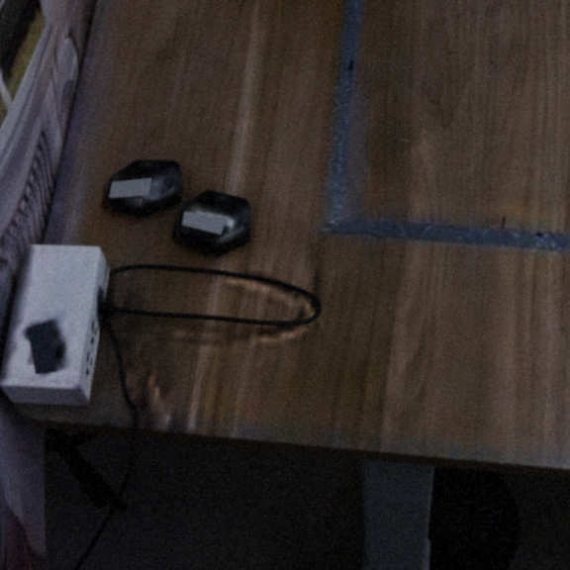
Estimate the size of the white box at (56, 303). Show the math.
True size ≈ 14.5 cm
Endpoints: (41, 403), (66, 245)
Size in pixels = √((66 - 41)² + (403 - 245)²) = 160 px
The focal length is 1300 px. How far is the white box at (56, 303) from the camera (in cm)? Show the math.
Distance = focal length · true size / size in pixels = 1300 · 14.5 / 160 = 117.8 cm
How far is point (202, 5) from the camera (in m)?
1.357
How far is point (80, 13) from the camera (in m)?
1.339
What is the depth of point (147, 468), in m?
2.020
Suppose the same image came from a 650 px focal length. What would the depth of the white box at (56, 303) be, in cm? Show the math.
Distance = focal length · true size / size in pixels = 650 · 14.5 / 160 = 58.9 cm
